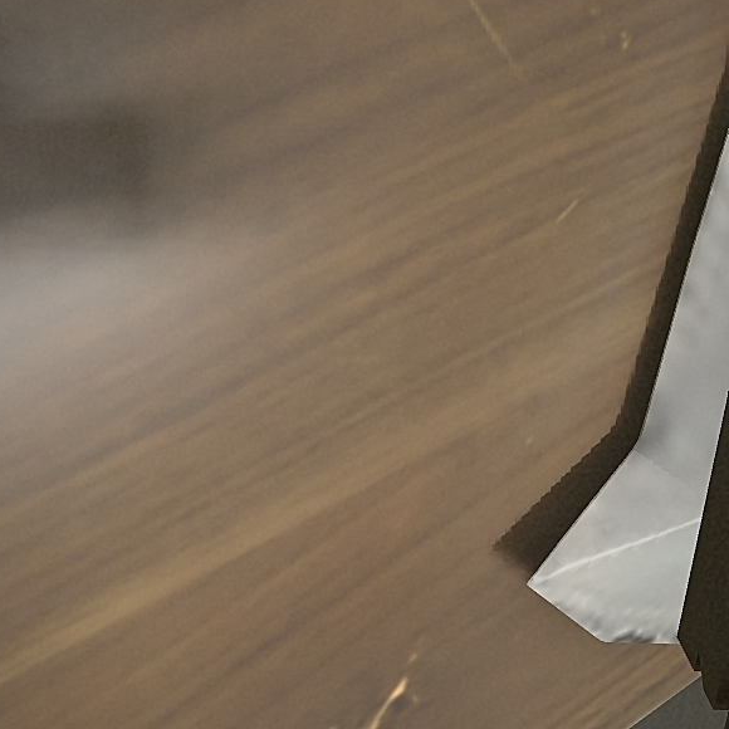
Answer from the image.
Operator: Along the approach vector, what's the offset from the TCP to the point at column 137, row 654? Answer in millimetres.
Robot: 80
Operator: the move, not forward, that aims the claw at the point at column 598, row 595? Answer in millimetres. Use signs: + is right and up.
Robot: +61, -91
Operator: Please report the left/right offset of the point at column 137, row 654 from the gripper. Answer in millimetres. Count right as positive.
Robot: -34
Operator: What lateral correction lines the TCP up with the point at column 351, row 321? Answer in millimetres. Use signs: + is right.
Robot: +5
Operator: I need the approach-axis distance from the fingertips to the point at column 598, row 595. Answer in millimetres.
Robot: 113
Operator: Relative to the claw's center line in the wrist camera, how far up or down is the point at column 137, row 654? Answer in millimetres. Positive means up.
Robot: -82
Operator: Measured only along the gripper's pointing direction, how far away from the fingertips is the point at column 351, row 321? Answer in millimetres.
Robot: 106
